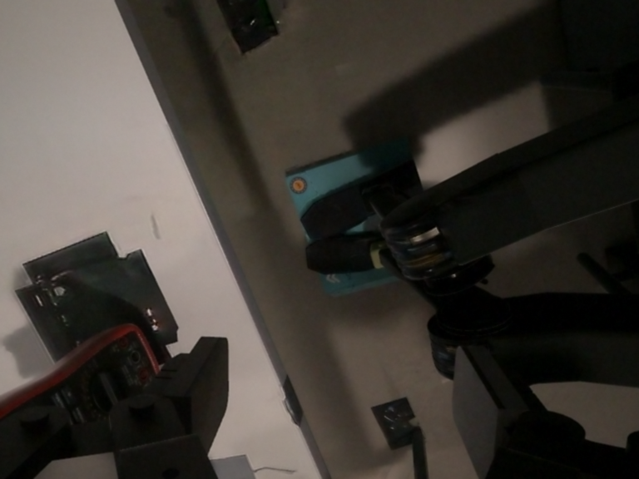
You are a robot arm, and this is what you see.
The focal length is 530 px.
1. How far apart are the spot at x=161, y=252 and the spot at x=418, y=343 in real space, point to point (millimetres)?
859
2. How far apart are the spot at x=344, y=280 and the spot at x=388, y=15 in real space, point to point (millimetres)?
543
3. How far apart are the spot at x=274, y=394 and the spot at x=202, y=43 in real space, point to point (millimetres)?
809
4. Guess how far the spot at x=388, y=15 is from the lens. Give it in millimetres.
1030
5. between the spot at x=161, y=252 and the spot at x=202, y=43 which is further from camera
spot at x=202, y=43
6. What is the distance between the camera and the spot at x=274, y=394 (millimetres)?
522
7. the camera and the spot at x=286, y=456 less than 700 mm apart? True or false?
True.
